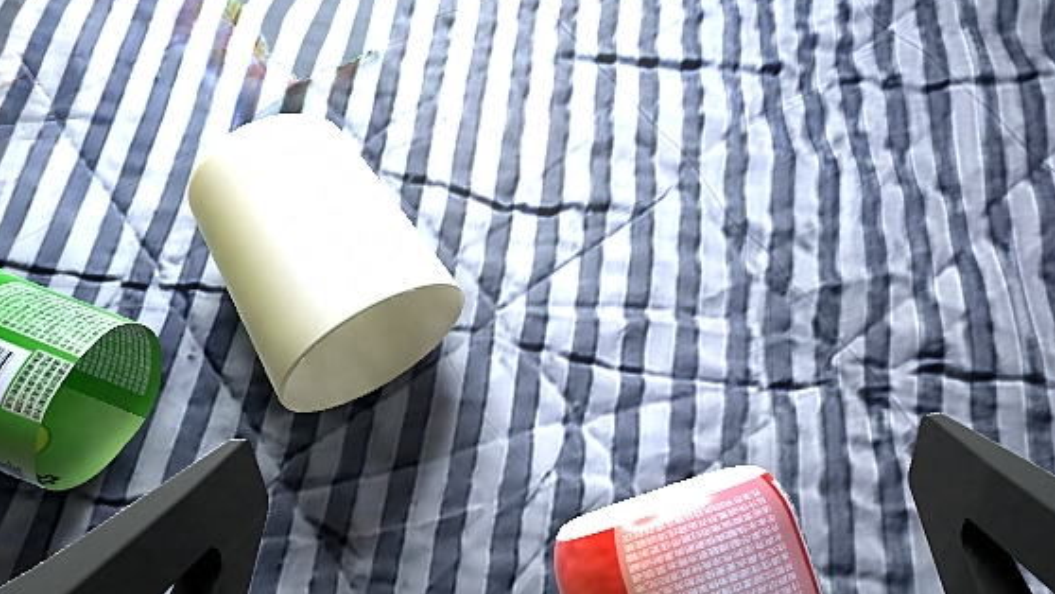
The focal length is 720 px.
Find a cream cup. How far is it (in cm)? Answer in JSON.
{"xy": [265, 193], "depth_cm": 25.4}
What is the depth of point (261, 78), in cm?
35.2
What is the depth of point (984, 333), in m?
0.312
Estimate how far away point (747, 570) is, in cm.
20.3
